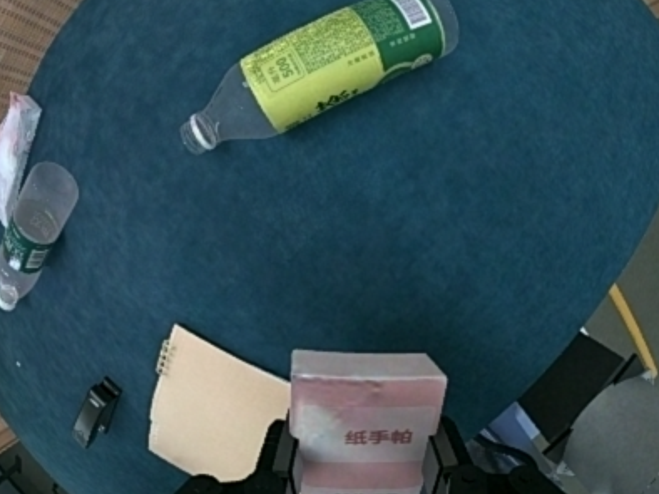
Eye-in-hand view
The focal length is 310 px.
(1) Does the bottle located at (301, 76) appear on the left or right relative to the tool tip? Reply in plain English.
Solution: Easy: left.
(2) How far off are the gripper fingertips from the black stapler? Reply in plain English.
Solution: Roughly 329 millimetres.
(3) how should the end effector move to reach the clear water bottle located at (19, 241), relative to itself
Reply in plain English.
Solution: Head 334 millimetres to the left, 53 millimetres up and 88 millimetres forward.
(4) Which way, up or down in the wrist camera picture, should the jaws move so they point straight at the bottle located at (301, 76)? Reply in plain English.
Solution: In the picture, up.
